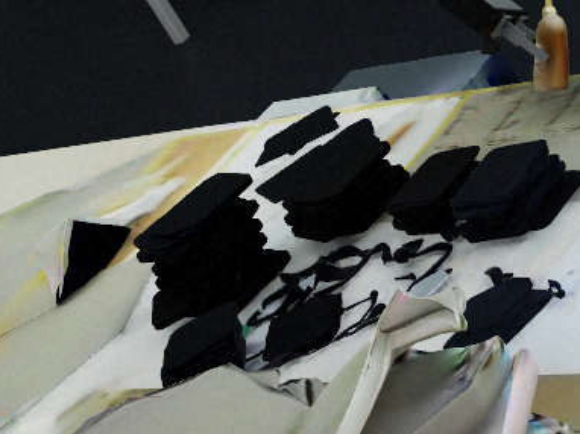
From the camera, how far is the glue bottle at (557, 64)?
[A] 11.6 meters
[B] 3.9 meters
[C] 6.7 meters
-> B
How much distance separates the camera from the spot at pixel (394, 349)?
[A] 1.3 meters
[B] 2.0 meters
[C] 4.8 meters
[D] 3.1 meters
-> D
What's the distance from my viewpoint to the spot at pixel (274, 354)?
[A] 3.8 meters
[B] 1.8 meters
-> A
